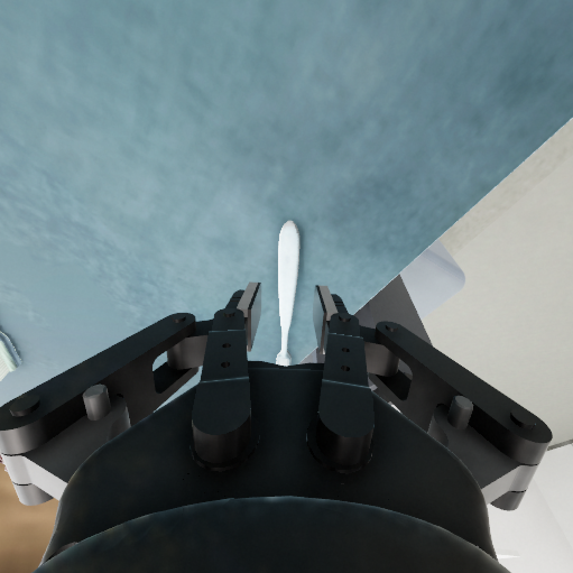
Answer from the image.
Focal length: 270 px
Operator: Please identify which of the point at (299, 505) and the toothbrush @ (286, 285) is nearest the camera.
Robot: The point at (299, 505) is the nearer one.
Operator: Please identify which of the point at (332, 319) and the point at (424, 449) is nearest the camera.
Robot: The point at (424, 449) is the nearer one.
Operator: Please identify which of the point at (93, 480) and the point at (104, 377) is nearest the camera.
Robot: The point at (93, 480) is the nearer one.
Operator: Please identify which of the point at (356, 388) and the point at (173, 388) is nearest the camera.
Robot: The point at (356, 388) is the nearer one.
